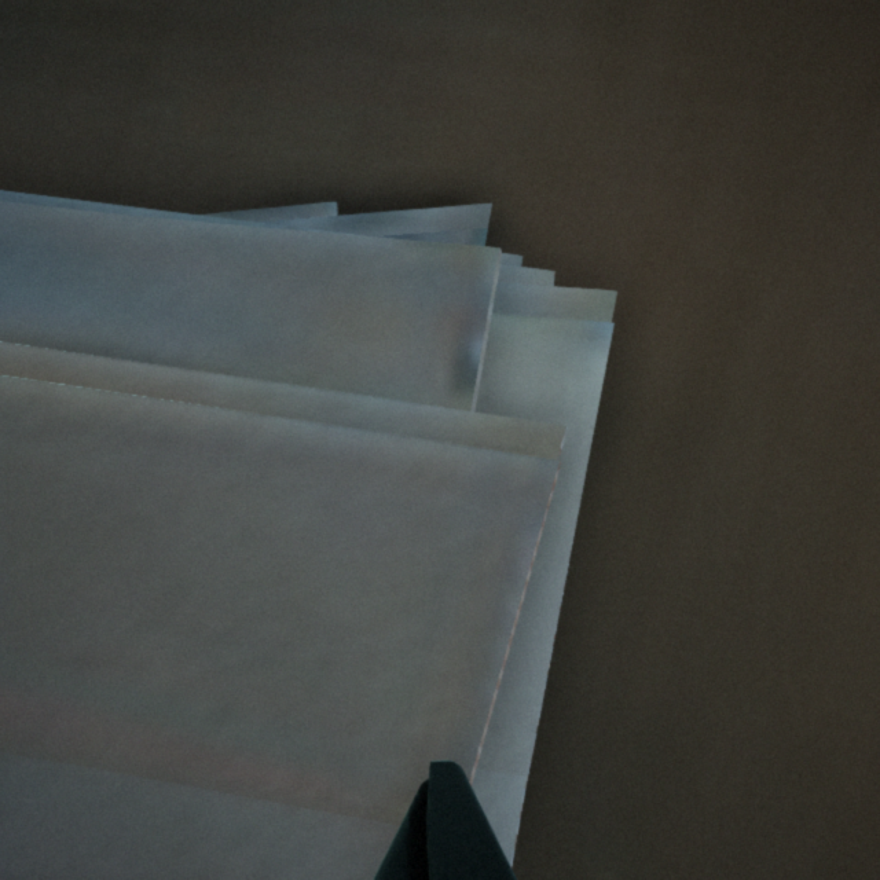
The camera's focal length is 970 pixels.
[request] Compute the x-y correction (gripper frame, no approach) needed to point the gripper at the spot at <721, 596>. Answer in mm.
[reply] Right: 57 millimeters, then down: 25 millimeters
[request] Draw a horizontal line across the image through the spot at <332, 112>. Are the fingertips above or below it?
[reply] Below
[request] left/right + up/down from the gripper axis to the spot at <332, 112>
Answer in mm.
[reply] Left: 23 millimeters, then up: 66 millimeters
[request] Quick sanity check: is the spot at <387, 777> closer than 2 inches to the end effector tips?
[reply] Yes
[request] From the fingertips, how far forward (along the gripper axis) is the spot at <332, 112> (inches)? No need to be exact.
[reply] Roughly 5 inches
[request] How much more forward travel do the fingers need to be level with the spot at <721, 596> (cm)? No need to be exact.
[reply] Roughly 9 centimeters
